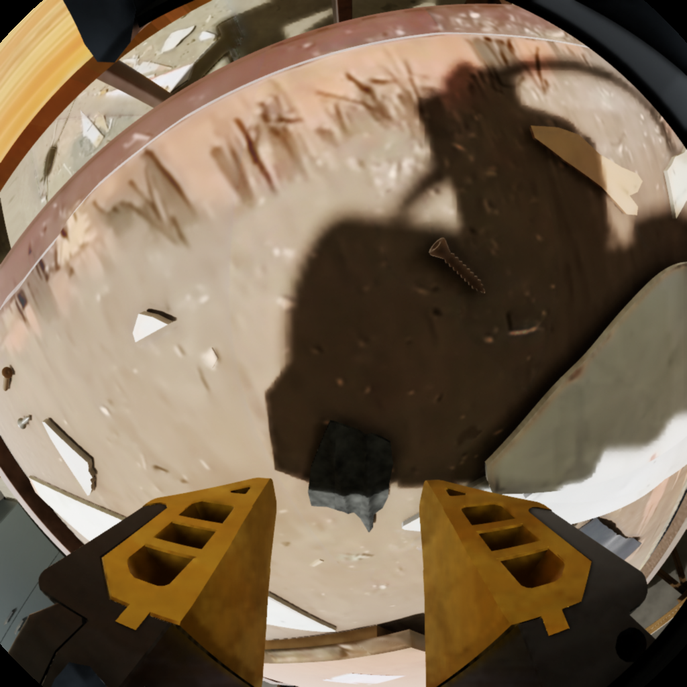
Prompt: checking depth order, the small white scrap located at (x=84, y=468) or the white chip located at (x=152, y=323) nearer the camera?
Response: The white chip

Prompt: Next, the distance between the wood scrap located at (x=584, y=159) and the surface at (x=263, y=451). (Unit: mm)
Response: 148 mm

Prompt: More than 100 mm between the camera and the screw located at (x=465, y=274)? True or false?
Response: False

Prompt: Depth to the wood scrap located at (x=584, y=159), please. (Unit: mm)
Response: 67 mm

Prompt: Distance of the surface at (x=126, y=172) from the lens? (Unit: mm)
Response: 75 mm

